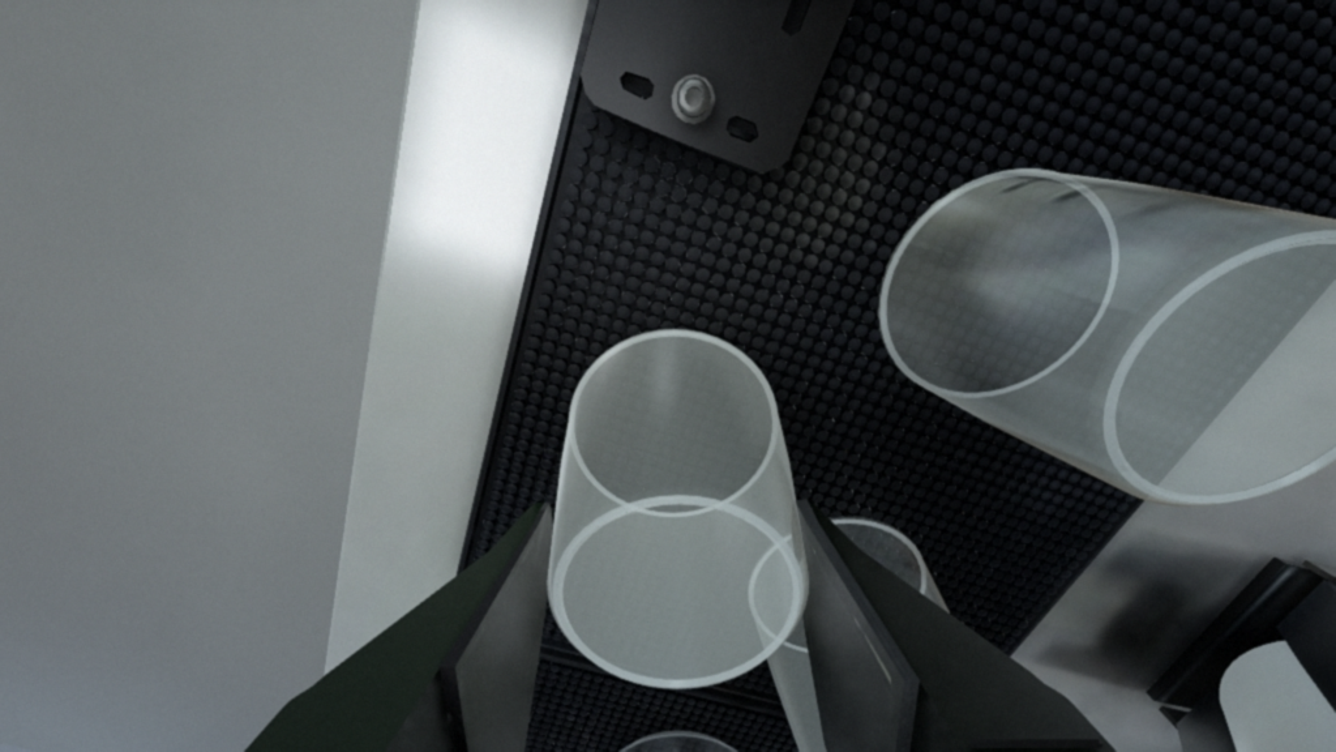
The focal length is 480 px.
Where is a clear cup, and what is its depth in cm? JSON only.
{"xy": [697, 439], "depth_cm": 12.8}
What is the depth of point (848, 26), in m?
0.158
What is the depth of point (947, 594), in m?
0.248
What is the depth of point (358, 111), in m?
0.885
